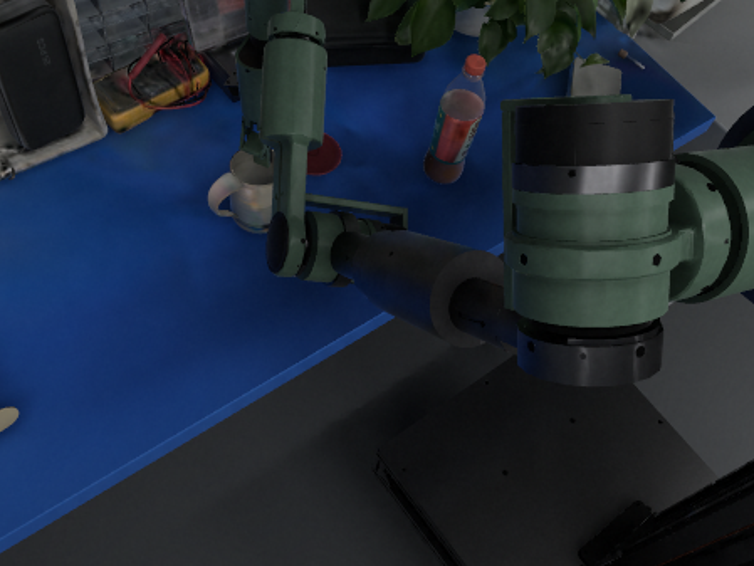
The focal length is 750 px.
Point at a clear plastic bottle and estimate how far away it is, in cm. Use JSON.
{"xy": [466, 104], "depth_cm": 105.5}
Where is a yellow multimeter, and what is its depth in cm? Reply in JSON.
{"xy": [153, 89], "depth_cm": 113.2}
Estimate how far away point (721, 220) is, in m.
0.424
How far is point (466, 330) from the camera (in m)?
0.536
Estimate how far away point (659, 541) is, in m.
1.169
